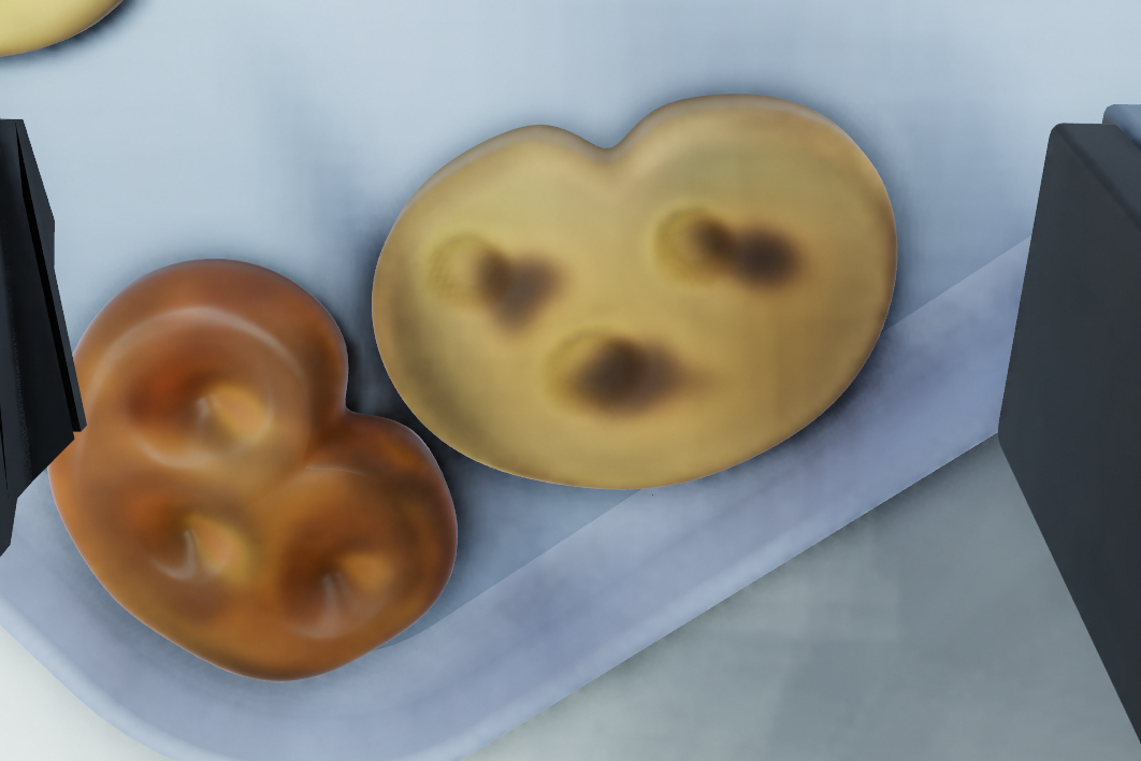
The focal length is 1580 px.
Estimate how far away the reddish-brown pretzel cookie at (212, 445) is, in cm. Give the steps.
Physical span ≈ 4.6 cm
Opposite edges: (107, 302), (366, 654)
Span in pixels = √((366 - 107)² + (654 - 302)²) = 437 px
Distance = focal length · physical span / span in pixels = 1580 · 4.6 / 437 = 16.6 cm
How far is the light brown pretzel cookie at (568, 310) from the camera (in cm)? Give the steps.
Physical span ≈ 4.9 cm
Opposite edges: (377, 343), (897, 254)
Span in pixels = √((897 - 377)² + (343 - 254)²) = 528 px
Distance = focal length · physical span / span in pixels = 1580 · 4.9 / 528 = 14.7 cm
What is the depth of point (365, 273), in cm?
15.8
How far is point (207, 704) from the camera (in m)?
0.176
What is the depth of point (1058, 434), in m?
0.079
